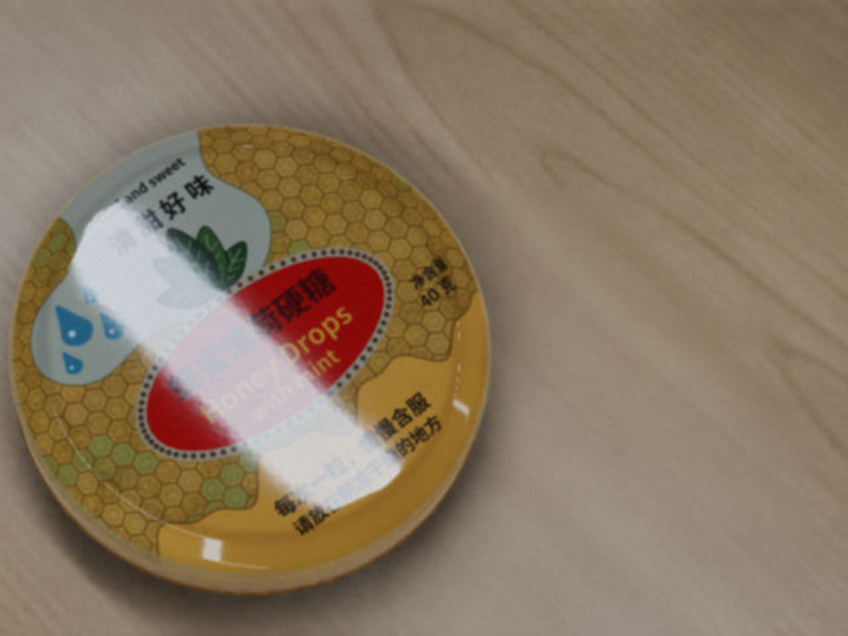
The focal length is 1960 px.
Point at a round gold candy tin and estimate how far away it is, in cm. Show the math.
Location: (268, 435)
Edges: (9, 359), (489, 359)
Apparent size = 489 − 9 = 480 px
Physical size ≈ 7.1 cm
Distance = focal length × physical size / apparent size = 1960 × 7.1 / 480 = 29.0 cm
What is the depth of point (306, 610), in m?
0.297
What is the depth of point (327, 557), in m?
0.281
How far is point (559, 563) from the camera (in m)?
0.302
